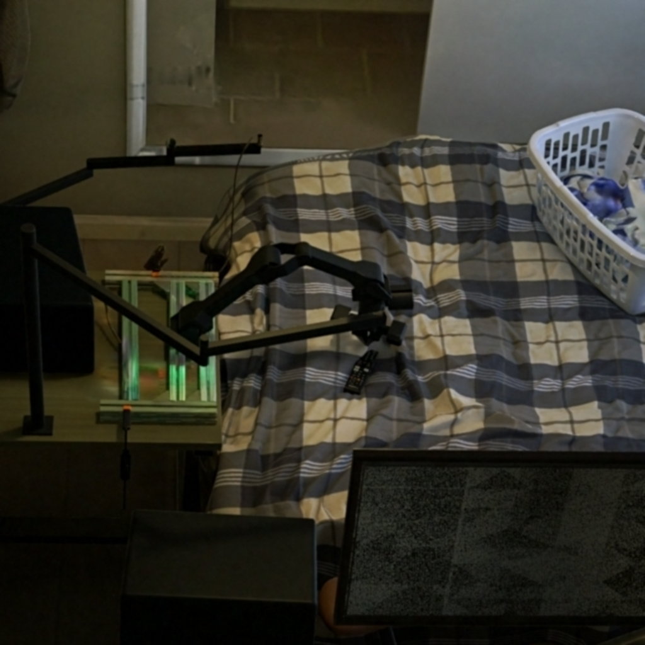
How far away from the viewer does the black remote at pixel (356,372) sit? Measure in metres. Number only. 4.51
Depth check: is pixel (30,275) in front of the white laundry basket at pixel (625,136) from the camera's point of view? Yes
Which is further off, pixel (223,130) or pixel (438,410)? pixel (223,130)
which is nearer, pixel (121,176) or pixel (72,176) pixel (72,176)
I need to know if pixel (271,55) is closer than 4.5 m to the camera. No
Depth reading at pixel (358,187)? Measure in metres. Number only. 5.03
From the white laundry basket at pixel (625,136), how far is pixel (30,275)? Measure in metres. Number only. 1.91
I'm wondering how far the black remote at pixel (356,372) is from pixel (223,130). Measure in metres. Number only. 1.46
